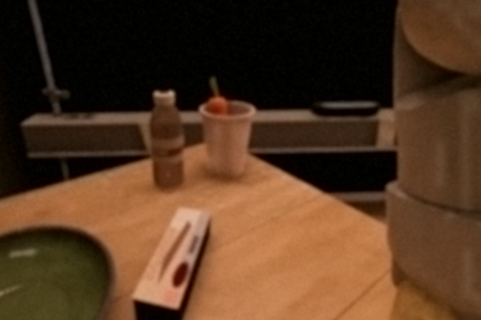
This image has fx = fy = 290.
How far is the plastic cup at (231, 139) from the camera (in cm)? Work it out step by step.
True size ≈ 8.1 cm
Edge pixels: (204, 139), (247, 139)
Size in the image = 247 - 204 = 43 px
Depth = focal length · true size / size in the image = 290 · 8.1 / 43 = 54.6 cm
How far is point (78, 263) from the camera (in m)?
0.35
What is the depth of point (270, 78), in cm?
105.7
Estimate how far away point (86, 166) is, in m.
1.17
